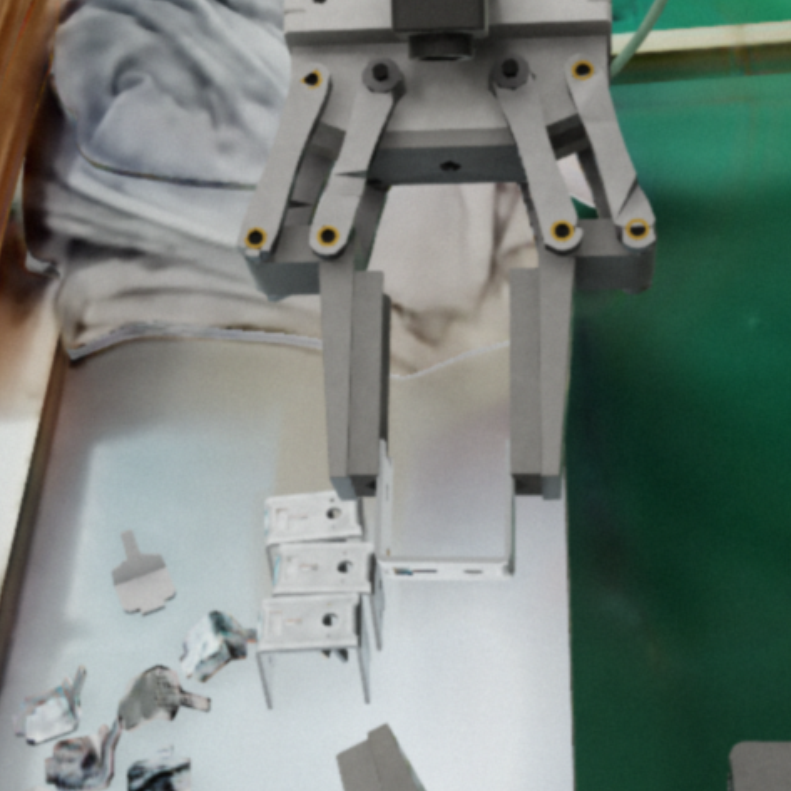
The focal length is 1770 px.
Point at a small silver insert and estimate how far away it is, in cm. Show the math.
Pixel: (47, 723)
Edges: (15, 735), (79, 697)
Size in pixels = sqrt((79 - 15)^2 + (735 - 697)^2) = 74 px
Actual size: about 2.5 cm
Distance from the camera = focal length * actual size / size in pixels = 1770 * 2.5 / 74 = 59.8 cm
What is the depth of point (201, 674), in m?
0.593
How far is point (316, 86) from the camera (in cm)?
48.1
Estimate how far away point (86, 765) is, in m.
0.574
